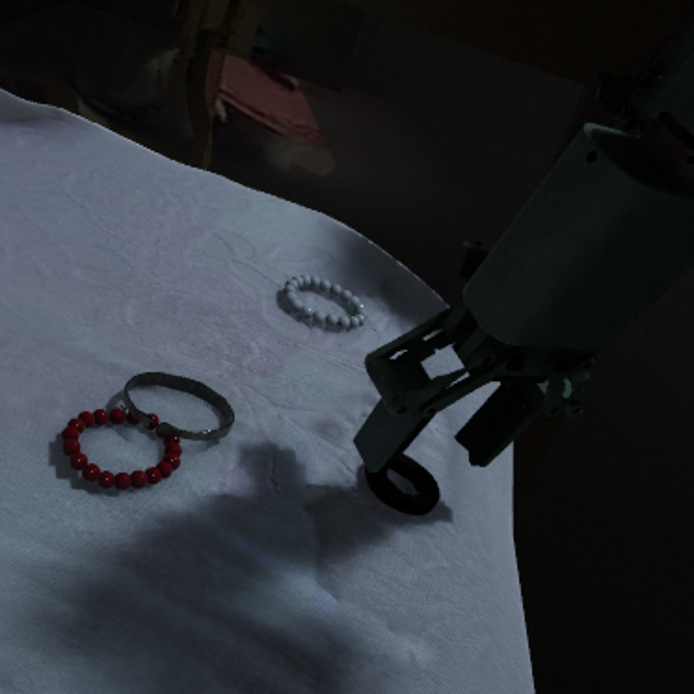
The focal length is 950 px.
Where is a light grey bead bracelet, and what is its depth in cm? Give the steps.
Position in the image: (302, 307)
Edges: (284, 286), (366, 319)
Span in the image = √((366 - 284)² + (319 - 286)²) = 88 px
Physical span ≈ 6.4 cm
Distance = focal length · physical span / span in the image = 950 · 6.4 / 88 = 69.1 cm
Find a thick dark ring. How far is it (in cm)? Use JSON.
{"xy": [427, 503], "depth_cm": 52.2}
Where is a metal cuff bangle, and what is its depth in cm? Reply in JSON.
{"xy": [229, 415], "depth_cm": 53.3}
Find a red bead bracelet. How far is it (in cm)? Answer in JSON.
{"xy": [90, 471], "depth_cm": 45.9}
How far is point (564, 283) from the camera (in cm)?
40.5
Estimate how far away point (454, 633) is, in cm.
46.1
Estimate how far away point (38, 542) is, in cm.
42.6
